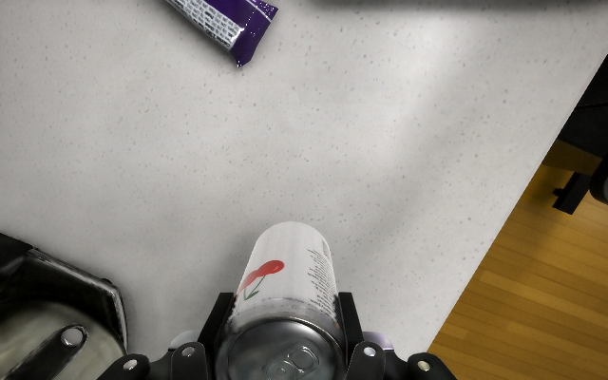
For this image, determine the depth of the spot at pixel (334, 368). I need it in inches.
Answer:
4.8in.
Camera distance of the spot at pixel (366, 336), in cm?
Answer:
12.6cm.
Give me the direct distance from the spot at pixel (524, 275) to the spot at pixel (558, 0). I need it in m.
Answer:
1.336m.
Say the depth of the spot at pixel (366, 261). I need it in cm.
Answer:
27.5cm.
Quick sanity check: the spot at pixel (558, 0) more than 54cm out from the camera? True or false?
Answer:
False.
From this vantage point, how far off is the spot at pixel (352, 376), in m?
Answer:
0.100m.
